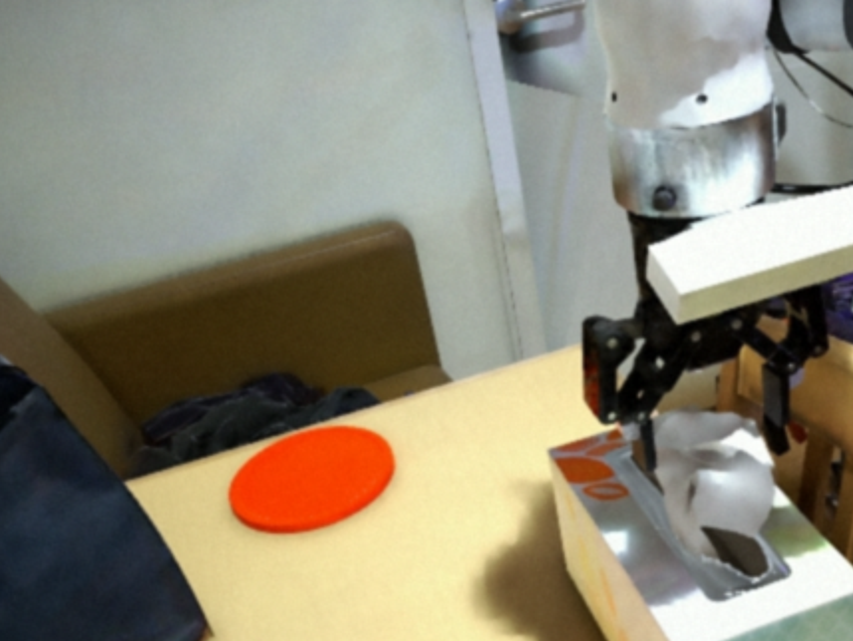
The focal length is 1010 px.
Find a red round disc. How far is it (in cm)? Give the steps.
Location: (285, 480)
Endpoints: (231, 506), (393, 452)
Size in the image = sqrt((393 - 231)^2 + (506 - 452)^2) = 171 px
Actual size: about 15.7 cm
Depth = focal length * actual size / size in the image = 1010 * 15.7 / 171 = 92.7 cm
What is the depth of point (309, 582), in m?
0.836
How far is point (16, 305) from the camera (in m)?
1.508
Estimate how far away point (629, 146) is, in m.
0.511
